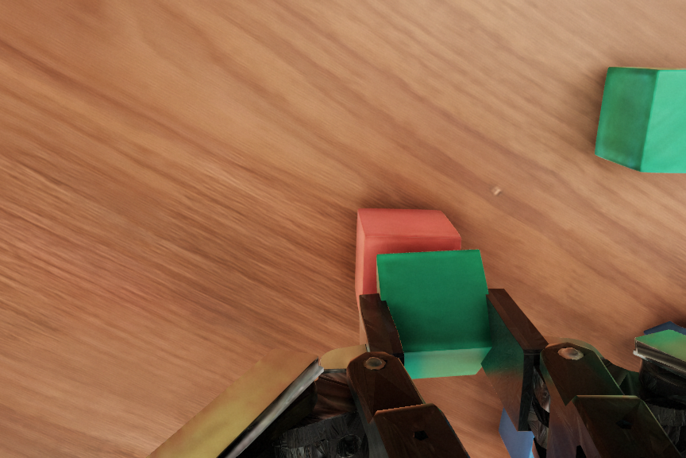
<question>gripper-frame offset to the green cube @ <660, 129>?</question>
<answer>Right 0.065 m, then up 0.053 m, then forward 0.010 m.</answer>
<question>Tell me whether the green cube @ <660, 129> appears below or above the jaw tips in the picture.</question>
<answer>Above.</answer>
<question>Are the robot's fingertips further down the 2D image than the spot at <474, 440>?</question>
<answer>No.</answer>
